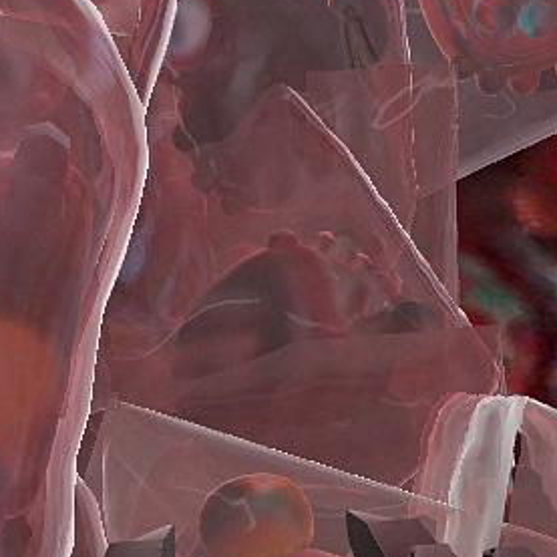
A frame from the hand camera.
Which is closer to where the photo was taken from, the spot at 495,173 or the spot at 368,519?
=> spot at 368,519
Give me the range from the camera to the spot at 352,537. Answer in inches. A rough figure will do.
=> 9
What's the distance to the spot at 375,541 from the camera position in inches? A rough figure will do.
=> 7
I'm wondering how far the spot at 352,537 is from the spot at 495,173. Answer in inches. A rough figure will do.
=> 9
